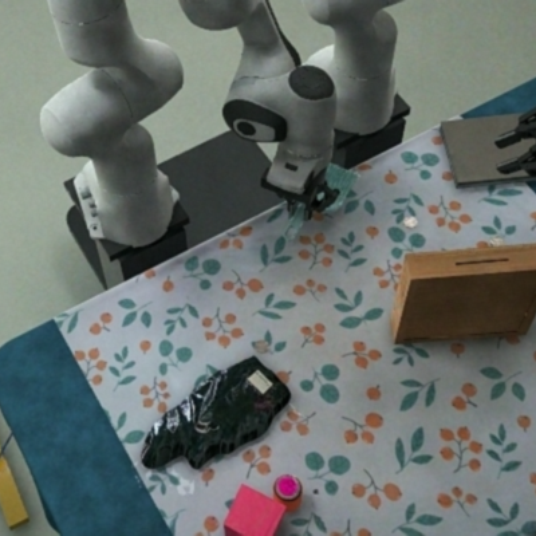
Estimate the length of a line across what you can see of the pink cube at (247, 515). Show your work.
True size ≈ 7.5 cm
Edge pixels: (230, 507), (275, 530)
Size in pixels = √((275 - 230)² + (530 - 507)²) = 51 px
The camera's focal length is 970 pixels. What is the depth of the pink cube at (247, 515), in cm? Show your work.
Depth = focal length × true size / size in pixels = 970 × 7.5 / 51 = 142.6 cm
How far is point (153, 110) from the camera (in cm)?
156.9
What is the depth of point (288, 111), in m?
1.503
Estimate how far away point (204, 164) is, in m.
2.619
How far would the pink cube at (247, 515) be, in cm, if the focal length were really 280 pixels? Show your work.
Depth = focal length × true size / size in pixels = 280 × 7.5 / 51 = 41.2 cm
